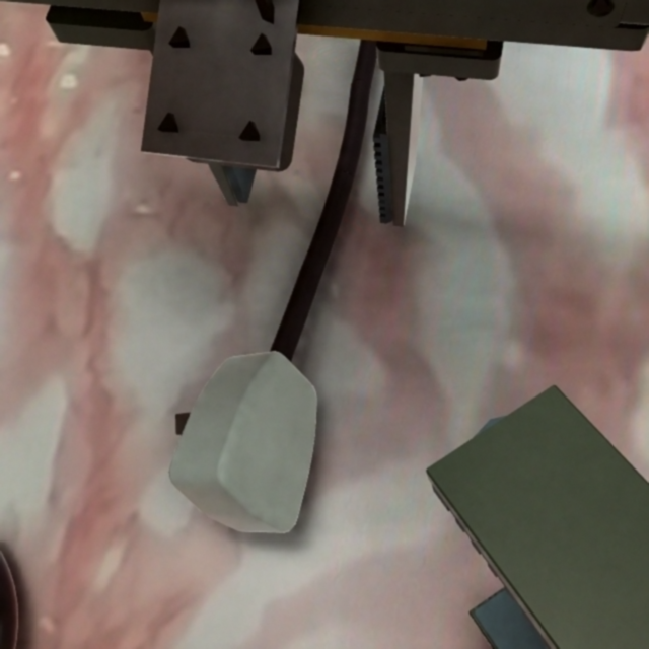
Which is nearer in depth, the spot at [161, 38] or the spot at [460, 481]? Answer: spot at [460, 481]
I need the actual distance from the spot at [542, 521] to the spot at [262, 518], not the on-screen one. [centimeters] Number only. Answer: 11.1
At what distance from the camera does the spot at [619, 469] appear? [centimeters] Number only. Answer: 10.9
Quick one: depth of the spot at [589, 465]? [centimeters] Number only. Answer: 11.1
Estimate how far from the lens the spot at [642, 20] is. [centimeters] Number only. Answer: 13.8
What's the distance to the spot at [262, 518] from the camera position? [centimeters] Number only. Answer: 20.5
Find the distance between the spot at [589, 465] and the spot at [619, 469]. [centimeters] Number only. Answer: 0.4
